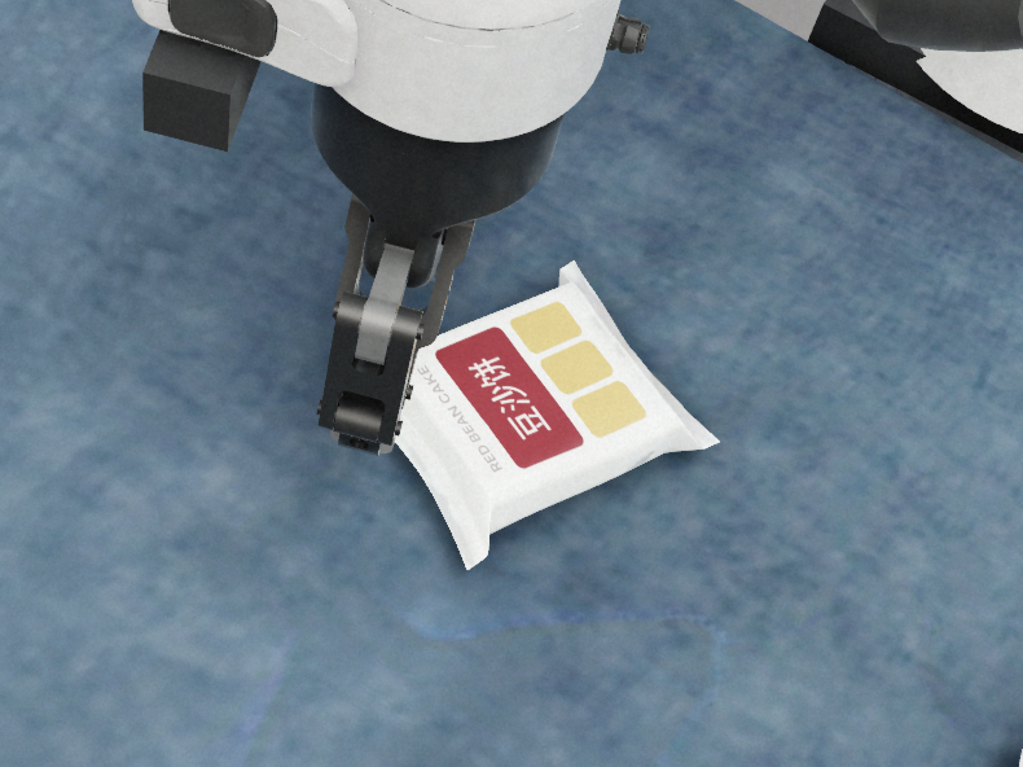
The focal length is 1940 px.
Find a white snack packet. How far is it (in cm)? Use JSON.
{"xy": [578, 384], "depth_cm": 71.8}
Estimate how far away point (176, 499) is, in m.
0.71
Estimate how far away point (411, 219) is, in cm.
57.0
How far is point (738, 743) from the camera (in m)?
0.68
